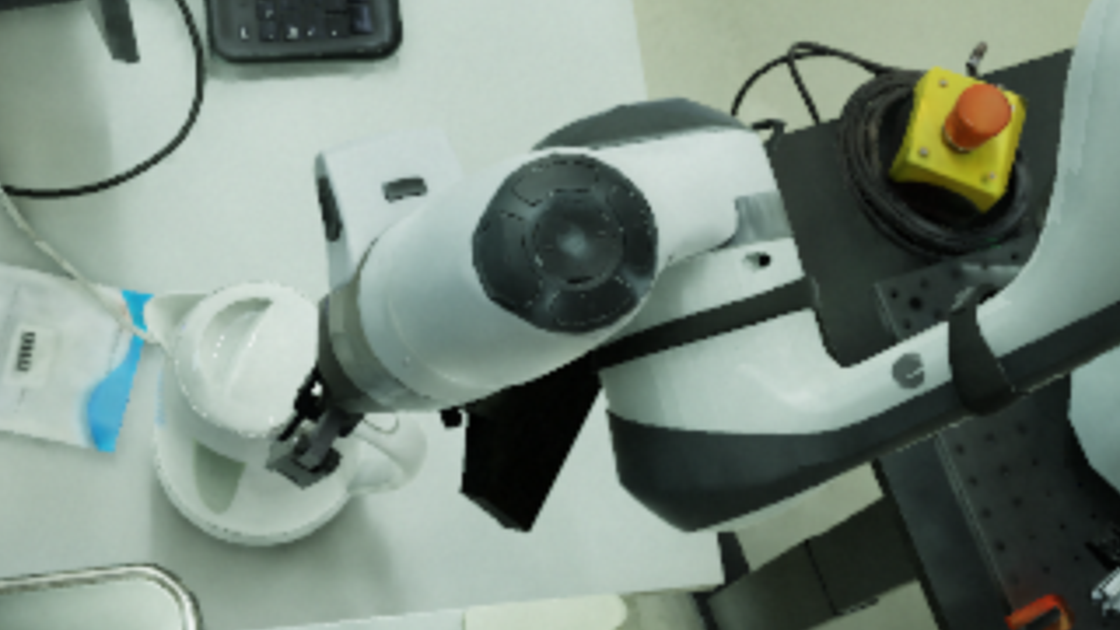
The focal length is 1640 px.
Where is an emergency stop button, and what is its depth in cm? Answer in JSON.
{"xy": [967, 117], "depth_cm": 116.3}
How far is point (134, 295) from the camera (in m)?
1.294
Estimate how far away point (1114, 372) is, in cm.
114.8
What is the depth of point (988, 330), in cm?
62.2
